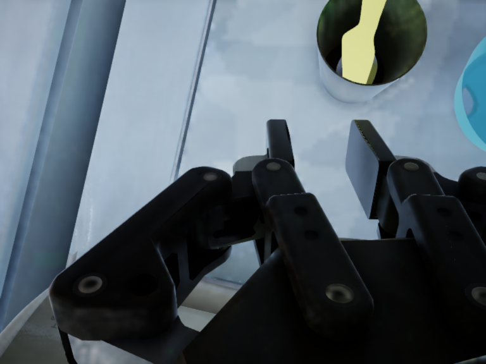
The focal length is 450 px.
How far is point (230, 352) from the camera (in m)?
0.07
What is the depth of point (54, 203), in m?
0.52
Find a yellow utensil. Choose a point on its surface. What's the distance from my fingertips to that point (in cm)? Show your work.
Where the fingertips would meet: pixel (315, 142), depth: about 17.4 cm
Yellow utensil: pixel (361, 59), depth: about 35.9 cm
Forward = object depth - fingertip depth = 35.9 - 17.4 = 18.5 cm
Right of the fingertips: about 6.7 cm
Down from the fingertips: about -8.4 cm
Straight-line distance = sqrt(forward^2 + right^2 + down^2) = sqrt(18.5^2 + 6.7^2 + (-8.4)^2) = 21.4 cm
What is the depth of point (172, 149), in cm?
43.0
